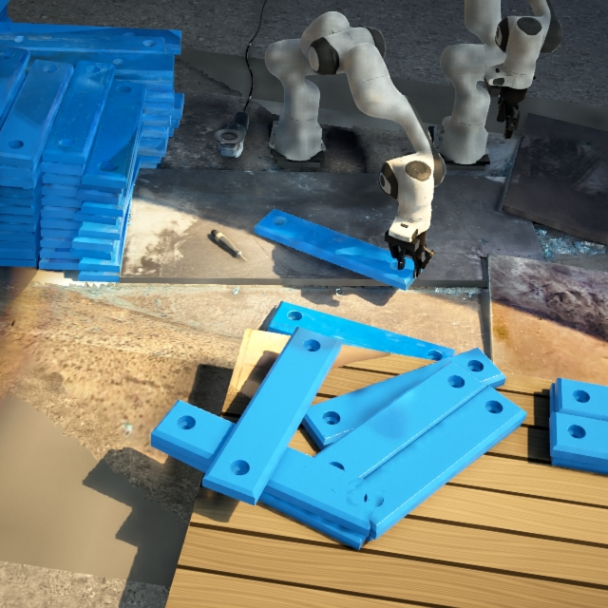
Q: What is the depth value of the blue plastic bar near [387, 268]?
1) 5.05 m 2) 2.92 m 3) 1.69 m
A: 2
Q: How much distance separates the camera from pixel [490, 117]?
1) 5.70 m 2) 3.73 m 3) 8.70 m
A: 2
Q: Where along the depth axis is pixel [331, 208], counting from the camera?
1) 1.74 m 2) 3.21 m 3) 0.94 m
A: 2
Q: If I'm looking through this camera, how far away is pixel [234, 199]?
1) 1.76 m 2) 3.20 m
A: 2
Q: Measure the straight-line distance from the blue plastic bar near [387, 268] to pixel [441, 378].
1) 0.64 m 2) 0.37 m 3) 0.21 m 4) 0.12 m
A: 1
Q: Let me know the depth of pixel [111, 217].
1) 2.83 m 2) 4.85 m
A: 1
Q: Tell me how far it is between pixel [361, 199] and pixel [111, 217].
1) 0.82 m 2) 1.48 m
A: 1
Q: Give the depth of pixel [121, 558] relative to the camera.
1) 2.15 m 2) 1.31 m 3) 0.80 m 4) 3.54 m
A: 1
